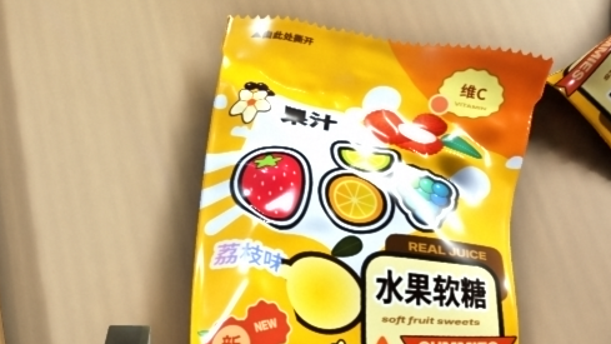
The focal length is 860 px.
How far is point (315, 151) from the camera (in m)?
0.224
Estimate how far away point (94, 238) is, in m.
0.238
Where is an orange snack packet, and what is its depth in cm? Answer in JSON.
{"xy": [298, 199], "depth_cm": 21.9}
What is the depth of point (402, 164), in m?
0.225
